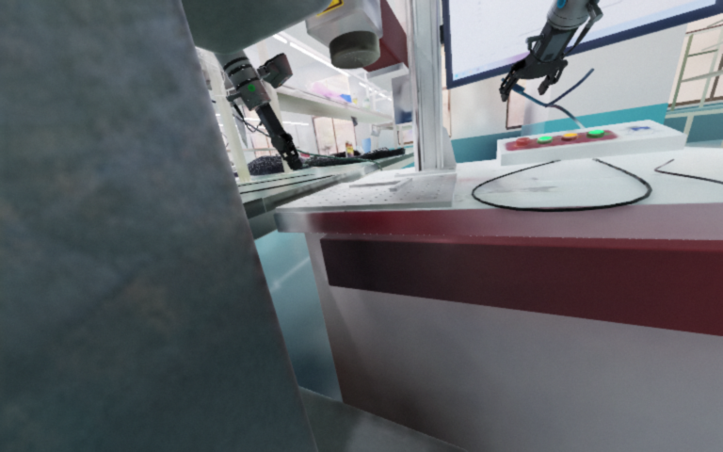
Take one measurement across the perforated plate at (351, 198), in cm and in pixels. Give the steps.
Actual span ≈ 31.7 cm
Edge pixels: (283, 204), (454, 190)
Apparent span = √((454 − 283)² + (204 − 190)²) = 172 px
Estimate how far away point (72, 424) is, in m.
0.08
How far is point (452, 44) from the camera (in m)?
0.56
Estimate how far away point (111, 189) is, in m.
0.09
